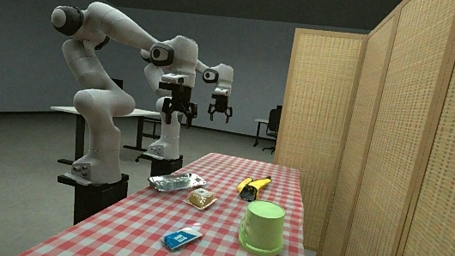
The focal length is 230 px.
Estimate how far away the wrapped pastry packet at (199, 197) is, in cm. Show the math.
Real size ~ 10.1 cm
Opposite edges: (189, 192), (211, 203)
Apparent size = sqrt((211 - 189)**2 + (203 - 192)**2) = 25 px
Depth = focal length * real size / apparent size = 230 * 10.1 / 25 = 92.9 cm
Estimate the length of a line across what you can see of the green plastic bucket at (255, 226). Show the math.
Real size ~ 15.7 cm
Opposite edges: (259, 248), (264, 200)
Apparent size = sqrt((264 - 259)**2 + (248 - 200)**2) = 48 px
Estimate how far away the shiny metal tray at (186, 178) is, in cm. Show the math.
Real size ~ 25.1 cm
Opposite edges: (152, 184), (202, 179)
Apparent size = sqrt((202 - 152)**2 + (184 - 179)**2) = 50 px
Depth = focal length * real size / apparent size = 230 * 25.1 / 50 = 115.5 cm
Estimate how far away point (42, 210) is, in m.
1.94
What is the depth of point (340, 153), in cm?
171.6
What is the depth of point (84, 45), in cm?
93.1
